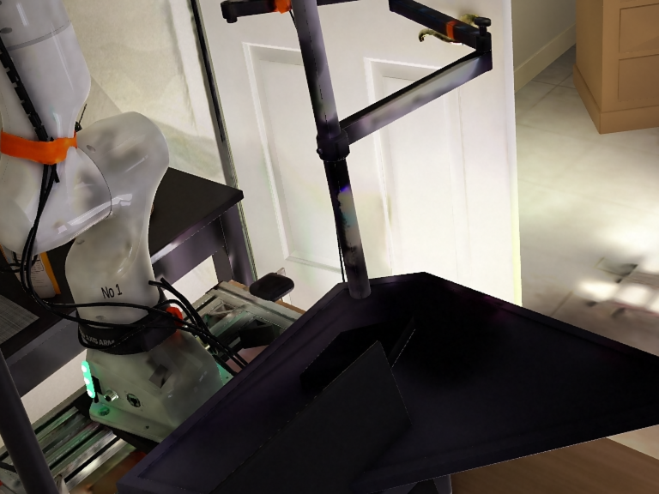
The point at [275, 3] — depth?
[A] 155 centimetres
[B] 78 centimetres
[C] 40 centimetres
Answer: A
Could you estimate how far the point at [1, 218] is from the camera?
[A] 403 centimetres
[B] 119 centimetres
[C] 65 centimetres
[D] 219 centimetres
Answer: B
Depth to the point at [319, 322], please.
[A] 64 centimetres
[B] 137 centimetres
Answer: B
What distance is the point at [510, 454] from the camera at?
[A] 114 centimetres
[B] 234 centimetres
[C] 335 centimetres
[D] 163 centimetres
Answer: A
How much distance separates the camera from the point at [359, 453]?
[A] 113 centimetres
[B] 33 centimetres
[C] 61 centimetres
[D] 210 centimetres
Answer: A
depth from camera for the point at [347, 471]
[A] 69 centimetres
[B] 112 centimetres
Answer: B
